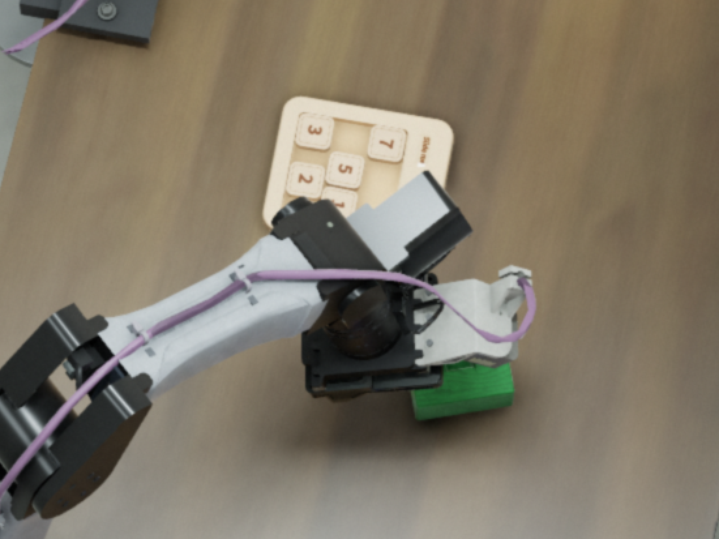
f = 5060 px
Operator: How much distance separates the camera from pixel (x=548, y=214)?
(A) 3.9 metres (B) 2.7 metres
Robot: (A) 3.9 metres
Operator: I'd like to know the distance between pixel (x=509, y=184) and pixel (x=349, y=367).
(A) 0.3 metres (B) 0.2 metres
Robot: (A) 0.3 metres
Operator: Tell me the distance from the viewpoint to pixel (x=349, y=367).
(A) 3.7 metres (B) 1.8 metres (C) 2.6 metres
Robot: (A) 3.7 metres
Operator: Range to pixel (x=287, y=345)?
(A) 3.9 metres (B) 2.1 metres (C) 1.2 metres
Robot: (A) 3.9 metres
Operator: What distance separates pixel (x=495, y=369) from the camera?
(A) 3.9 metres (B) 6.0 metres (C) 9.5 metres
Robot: (A) 3.9 metres
